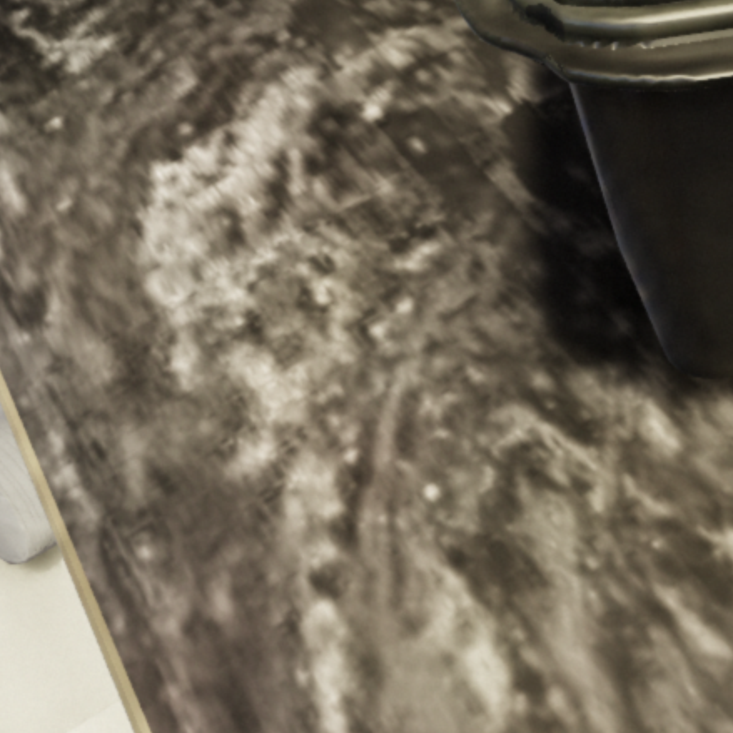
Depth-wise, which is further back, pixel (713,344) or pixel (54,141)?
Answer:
pixel (54,141)
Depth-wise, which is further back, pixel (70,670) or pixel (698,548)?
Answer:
pixel (70,670)
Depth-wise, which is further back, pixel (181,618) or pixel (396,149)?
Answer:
pixel (396,149)
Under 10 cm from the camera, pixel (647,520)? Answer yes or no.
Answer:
no
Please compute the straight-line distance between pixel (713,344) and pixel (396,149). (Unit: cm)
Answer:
9.0 cm
